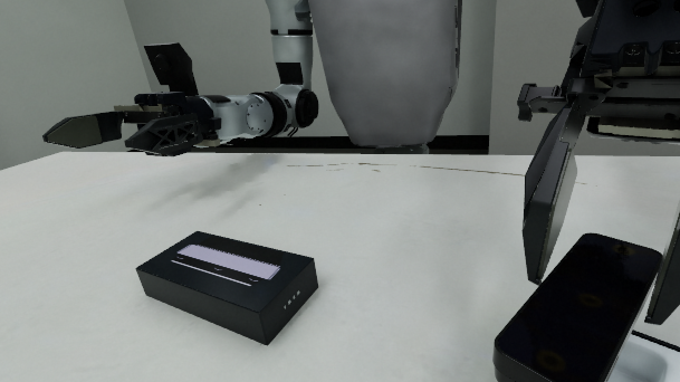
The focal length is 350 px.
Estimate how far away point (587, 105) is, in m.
0.139
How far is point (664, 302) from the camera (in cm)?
10.9
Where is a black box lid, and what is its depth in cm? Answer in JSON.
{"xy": [211, 292], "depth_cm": 20.4}
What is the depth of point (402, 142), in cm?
53.7
